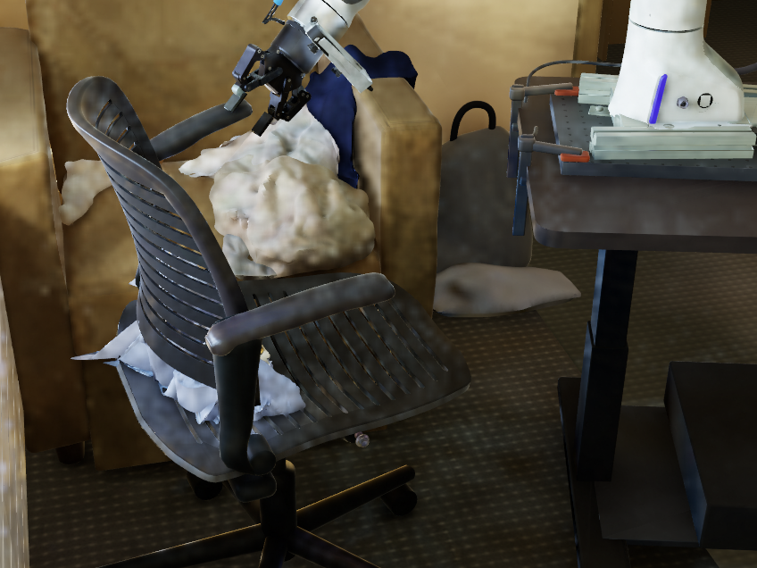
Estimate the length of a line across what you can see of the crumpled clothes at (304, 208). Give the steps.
Physical size: about 28.3 cm
Edge pixels: (215, 224), (368, 198)
Apparent size = sqrt((368 - 215)^2 + (224 - 198)^2) = 155 px
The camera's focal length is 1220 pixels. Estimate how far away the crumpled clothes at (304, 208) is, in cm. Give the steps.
Distance = focal length * physical size / apparent size = 1220 * 28.3 / 155 = 222.7 cm
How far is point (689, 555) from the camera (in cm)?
221.4
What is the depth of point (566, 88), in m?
1.994
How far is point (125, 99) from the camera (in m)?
1.794
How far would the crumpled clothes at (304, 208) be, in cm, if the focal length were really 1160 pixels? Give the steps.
Distance = focal length * physical size / apparent size = 1160 * 28.3 / 155 = 211.8 cm
